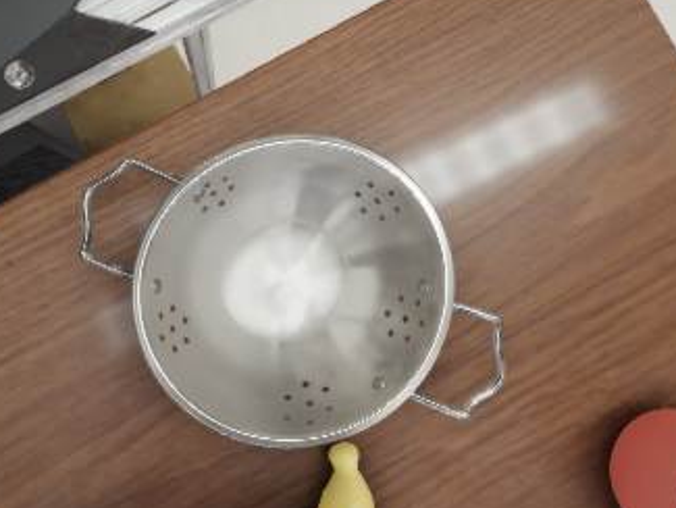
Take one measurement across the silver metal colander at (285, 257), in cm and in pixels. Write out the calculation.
Real size ≈ 10.0 cm
Endpoints: (268, 135), (313, 445)
Apparent size = sqrt((313 - 268)^2 + (445 - 135)^2) = 313 px
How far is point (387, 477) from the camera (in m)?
0.195
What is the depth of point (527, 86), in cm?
21.1
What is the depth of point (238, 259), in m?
0.191
